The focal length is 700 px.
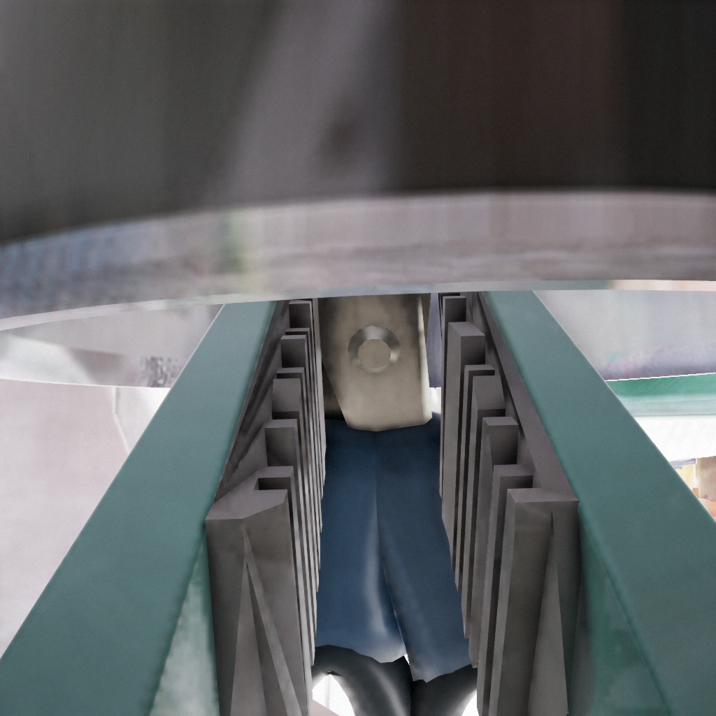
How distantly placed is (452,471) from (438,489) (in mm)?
27

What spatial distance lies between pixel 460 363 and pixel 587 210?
0.108 ft

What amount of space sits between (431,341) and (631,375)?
1.13 inches

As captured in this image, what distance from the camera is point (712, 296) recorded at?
81 millimetres

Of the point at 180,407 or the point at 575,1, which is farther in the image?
the point at 180,407

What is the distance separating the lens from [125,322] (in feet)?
0.278

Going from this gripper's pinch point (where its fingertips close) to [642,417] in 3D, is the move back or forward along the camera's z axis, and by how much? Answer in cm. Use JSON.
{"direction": "forward", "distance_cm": 29.3}

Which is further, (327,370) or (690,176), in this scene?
(327,370)

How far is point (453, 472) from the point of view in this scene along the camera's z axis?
64mm

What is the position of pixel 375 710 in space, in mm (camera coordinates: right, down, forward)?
(3, 55, 109)

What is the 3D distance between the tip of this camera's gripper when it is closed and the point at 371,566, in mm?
33

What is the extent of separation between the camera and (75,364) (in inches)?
3.03

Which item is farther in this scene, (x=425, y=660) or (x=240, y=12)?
(x=425, y=660)

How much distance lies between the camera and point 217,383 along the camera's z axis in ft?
0.169

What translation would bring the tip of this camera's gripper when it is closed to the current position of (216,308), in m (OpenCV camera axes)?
(-0.022, -0.007, 0.015)

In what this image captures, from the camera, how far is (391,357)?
0.083m

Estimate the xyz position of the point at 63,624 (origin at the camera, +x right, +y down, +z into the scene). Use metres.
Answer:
(-0.013, 0.012, 0.031)

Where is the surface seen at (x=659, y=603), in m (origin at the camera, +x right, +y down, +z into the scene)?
(0.014, 0.011, 0.031)

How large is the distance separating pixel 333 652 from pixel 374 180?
0.093 m

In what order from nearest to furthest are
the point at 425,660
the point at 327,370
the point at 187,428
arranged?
1. the point at 187,428
2. the point at 327,370
3. the point at 425,660

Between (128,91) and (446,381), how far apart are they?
0.045m

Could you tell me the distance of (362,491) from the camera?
9.1cm

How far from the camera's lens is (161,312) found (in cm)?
9.0

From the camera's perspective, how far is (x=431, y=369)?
4.11 inches

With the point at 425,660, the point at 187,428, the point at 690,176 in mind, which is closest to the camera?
the point at 690,176

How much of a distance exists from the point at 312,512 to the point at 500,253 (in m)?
0.040
